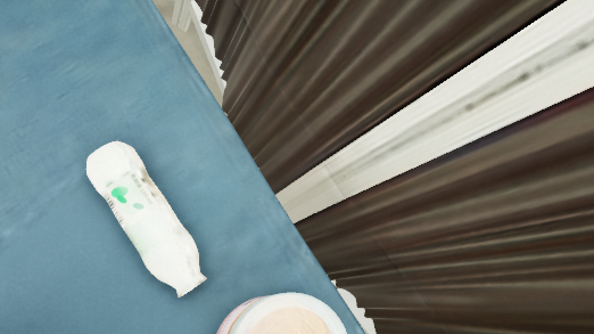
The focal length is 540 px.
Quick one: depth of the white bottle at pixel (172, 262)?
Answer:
36.5 cm.
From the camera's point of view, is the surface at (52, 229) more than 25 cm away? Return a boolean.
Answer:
True
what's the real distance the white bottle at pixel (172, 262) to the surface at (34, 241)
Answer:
9.8 cm.
